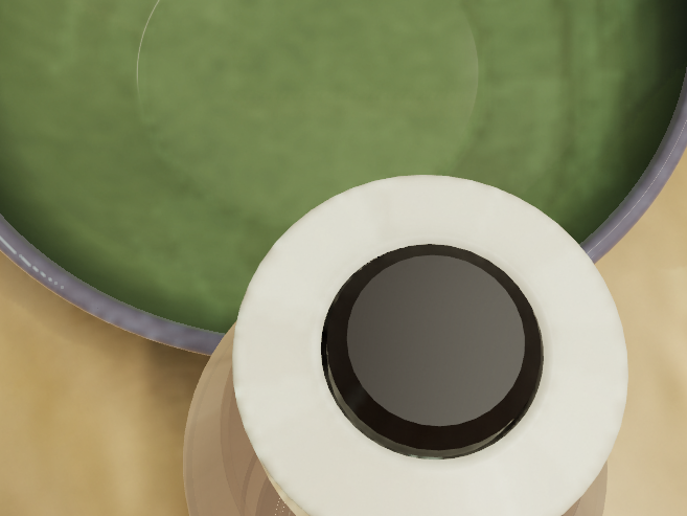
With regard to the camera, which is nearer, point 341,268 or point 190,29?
point 341,268

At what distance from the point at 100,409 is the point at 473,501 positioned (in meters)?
0.19

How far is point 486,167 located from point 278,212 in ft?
0.20

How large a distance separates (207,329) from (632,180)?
4.25 inches

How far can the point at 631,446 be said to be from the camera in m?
0.24

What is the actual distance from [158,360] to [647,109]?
0.482ft

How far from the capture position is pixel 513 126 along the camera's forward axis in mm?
265

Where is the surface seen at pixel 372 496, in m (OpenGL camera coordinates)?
(0.002, -0.019, -0.070)

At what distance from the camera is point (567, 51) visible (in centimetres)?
26.7

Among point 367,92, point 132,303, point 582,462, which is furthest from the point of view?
point 367,92

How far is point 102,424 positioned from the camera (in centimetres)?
24.4

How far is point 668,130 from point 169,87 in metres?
0.14

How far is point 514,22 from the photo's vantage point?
27.8 cm

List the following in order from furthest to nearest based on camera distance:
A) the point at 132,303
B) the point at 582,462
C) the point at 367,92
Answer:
the point at 367,92 → the point at 132,303 → the point at 582,462

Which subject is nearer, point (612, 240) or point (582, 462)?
point (582, 462)

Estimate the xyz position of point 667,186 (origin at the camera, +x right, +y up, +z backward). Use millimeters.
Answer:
(97, 21, -272)

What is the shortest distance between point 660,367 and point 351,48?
0.13 metres

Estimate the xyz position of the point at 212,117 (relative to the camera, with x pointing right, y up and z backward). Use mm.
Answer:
(-39, 41, -271)

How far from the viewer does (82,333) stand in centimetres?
25.3

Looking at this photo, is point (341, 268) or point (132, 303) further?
point (132, 303)

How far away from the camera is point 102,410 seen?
0.24m

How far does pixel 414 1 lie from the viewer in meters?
0.29

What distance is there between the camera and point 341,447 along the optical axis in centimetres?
7.1
